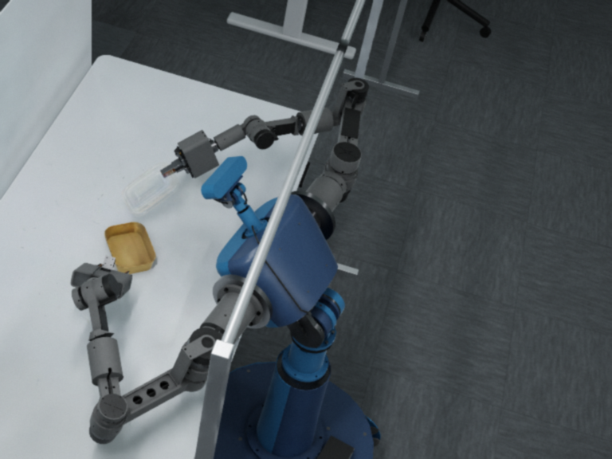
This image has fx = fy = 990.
I'm wondering how far the clear takeout box lid at column 144, row 196 is from point column 203, row 95. Tell me briefly.
It's about 0.61 m.
Can you tell how far the clear takeout box lid at column 144, row 196 is from the camera? Tell me briefly.
Maybe 2.88 m.
I need to know which of point column 344, row 41 and the brown takeout box tray at column 136, row 257 is farther from the camera. Tell me briefly.
The more distant is the brown takeout box tray at column 136, row 257.
What is the depth value of point column 203, row 95? Tell me briefly.
Looks like 3.36 m.
Which is the closer of the two, point column 500, row 404 or point column 9, row 209? Tell me briefly.
The nearer one is point column 9, row 209.
Camera distance of point column 19, row 227? Tell me briefly.
2.84 m or so.
Pick the nearer of point column 527, row 302 and point column 319, row 217. Tell me briefly.
Point column 319, row 217 is nearer the lens.
Please estimate how far point column 19, row 227 lies from the brown takeout box tray at column 136, row 257. Tell me briefly.
About 0.35 m.
